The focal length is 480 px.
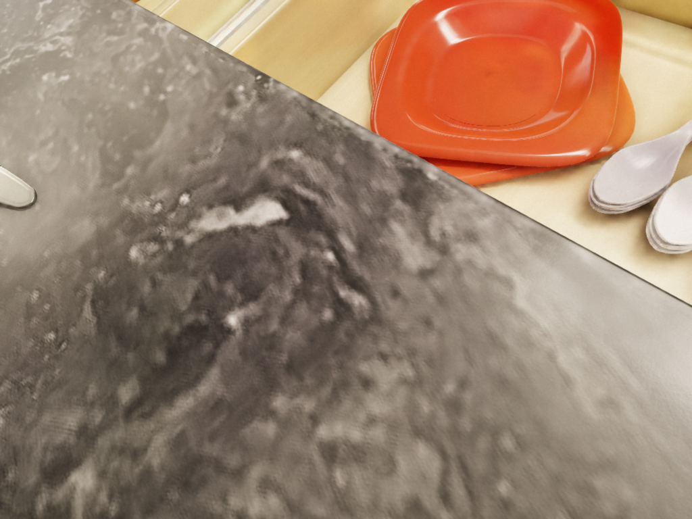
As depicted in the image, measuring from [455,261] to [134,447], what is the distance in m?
0.090

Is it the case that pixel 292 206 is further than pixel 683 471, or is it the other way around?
pixel 292 206

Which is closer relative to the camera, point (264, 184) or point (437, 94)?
point (264, 184)

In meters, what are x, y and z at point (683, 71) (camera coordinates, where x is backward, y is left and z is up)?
(-0.303, -0.214, 0.119)

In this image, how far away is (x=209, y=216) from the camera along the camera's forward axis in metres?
0.141

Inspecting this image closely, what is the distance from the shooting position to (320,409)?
0.109m

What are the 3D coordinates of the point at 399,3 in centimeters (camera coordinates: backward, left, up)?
(-37.3, -4.1, 20.0)

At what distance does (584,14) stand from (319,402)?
0.327 metres

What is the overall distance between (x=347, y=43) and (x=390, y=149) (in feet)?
0.830

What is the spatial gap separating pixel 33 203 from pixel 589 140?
0.274 m

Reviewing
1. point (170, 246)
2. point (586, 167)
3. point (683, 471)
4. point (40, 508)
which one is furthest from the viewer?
point (586, 167)

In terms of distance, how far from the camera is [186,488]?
0.355 feet

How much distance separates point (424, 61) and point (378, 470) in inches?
12.19

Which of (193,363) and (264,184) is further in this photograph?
(264,184)

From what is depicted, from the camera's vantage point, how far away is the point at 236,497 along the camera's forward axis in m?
0.105

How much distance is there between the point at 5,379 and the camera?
0.433 feet

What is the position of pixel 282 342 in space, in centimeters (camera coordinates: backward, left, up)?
(-11.8, 1.6, -2.0)

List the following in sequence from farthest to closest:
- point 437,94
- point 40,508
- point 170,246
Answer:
1. point 437,94
2. point 170,246
3. point 40,508

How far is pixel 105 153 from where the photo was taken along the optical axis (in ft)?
0.534

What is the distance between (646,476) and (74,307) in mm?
145

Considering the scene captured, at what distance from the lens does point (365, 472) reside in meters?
0.101

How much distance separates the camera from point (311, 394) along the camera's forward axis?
11.1cm

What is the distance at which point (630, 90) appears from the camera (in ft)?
1.002
